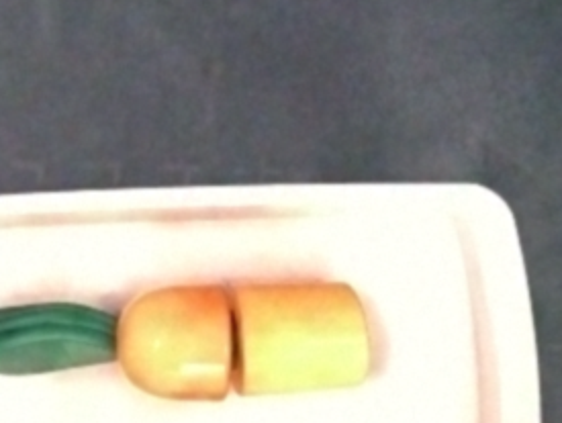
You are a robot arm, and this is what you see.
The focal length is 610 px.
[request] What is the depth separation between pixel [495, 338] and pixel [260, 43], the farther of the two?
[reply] 10.1 cm.
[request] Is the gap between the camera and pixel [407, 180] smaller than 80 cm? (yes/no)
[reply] Yes.
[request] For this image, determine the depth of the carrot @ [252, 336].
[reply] 19.3 cm.
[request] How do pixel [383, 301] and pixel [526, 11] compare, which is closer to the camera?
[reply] Pixel [383, 301].
